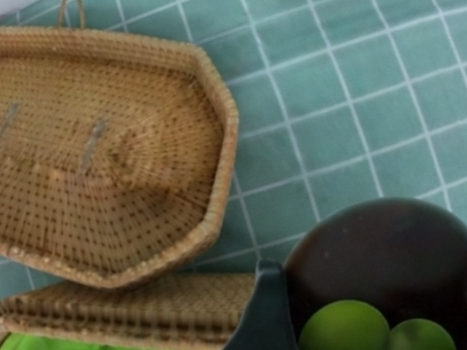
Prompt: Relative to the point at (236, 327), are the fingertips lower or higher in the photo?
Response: The fingertips are higher in the photo.

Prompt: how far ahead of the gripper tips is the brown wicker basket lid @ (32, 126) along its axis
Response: Close to 168 mm.

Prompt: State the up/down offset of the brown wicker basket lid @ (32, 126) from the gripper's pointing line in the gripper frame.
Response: Should be 6 mm up.

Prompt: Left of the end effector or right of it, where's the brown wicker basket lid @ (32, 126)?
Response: That's left.

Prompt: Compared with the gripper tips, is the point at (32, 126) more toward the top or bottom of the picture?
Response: The point at (32, 126) is nearer the top of the picture than the gripper tips.

